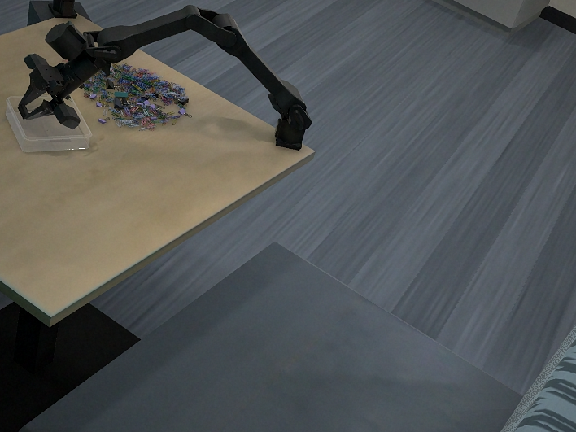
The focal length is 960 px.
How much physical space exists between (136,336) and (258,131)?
76.1 centimetres

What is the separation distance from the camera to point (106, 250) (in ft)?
6.189

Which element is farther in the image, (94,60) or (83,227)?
(94,60)

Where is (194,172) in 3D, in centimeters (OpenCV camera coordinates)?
(-21.2, -9.9, 217.9)

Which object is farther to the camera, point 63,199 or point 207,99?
point 207,99

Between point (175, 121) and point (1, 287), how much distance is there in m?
0.722

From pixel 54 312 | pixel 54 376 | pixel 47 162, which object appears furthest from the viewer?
pixel 54 376

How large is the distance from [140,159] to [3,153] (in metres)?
0.296

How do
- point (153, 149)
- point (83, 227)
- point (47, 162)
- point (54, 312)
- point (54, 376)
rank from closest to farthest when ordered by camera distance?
1. point (54, 312)
2. point (83, 227)
3. point (47, 162)
4. point (153, 149)
5. point (54, 376)

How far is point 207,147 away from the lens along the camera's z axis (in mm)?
2273

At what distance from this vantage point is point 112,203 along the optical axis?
6.597 ft

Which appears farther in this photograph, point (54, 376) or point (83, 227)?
point (54, 376)

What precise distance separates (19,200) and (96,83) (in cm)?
52.6

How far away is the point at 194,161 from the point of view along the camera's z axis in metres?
2.214

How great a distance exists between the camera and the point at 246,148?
2.315 metres

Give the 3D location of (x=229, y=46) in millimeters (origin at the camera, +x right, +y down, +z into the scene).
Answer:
(-128, -373, 2126)

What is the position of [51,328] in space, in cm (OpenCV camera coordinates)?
(-61.4, 29.2, 250.9)

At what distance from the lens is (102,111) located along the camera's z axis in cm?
228.4

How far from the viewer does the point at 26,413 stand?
96.46 inches

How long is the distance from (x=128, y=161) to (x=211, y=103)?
0.374 metres

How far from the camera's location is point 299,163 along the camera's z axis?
92.12 inches

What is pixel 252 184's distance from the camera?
86.62 inches

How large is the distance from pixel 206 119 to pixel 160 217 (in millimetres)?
438
